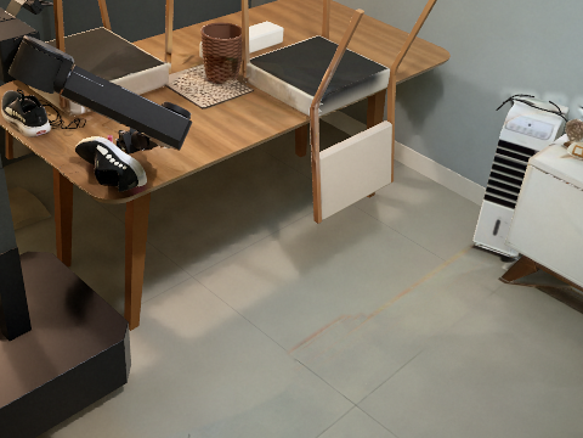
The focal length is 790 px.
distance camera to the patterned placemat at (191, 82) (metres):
3.02
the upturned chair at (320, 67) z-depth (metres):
3.01
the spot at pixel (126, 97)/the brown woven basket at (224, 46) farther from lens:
brown woven basket at (224, 46)
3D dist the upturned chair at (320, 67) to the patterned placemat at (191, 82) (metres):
0.49
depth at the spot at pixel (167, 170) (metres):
2.52
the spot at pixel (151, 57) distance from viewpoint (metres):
2.96
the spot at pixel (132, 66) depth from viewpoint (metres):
2.89
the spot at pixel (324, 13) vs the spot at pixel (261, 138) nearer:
spot at pixel (261, 138)
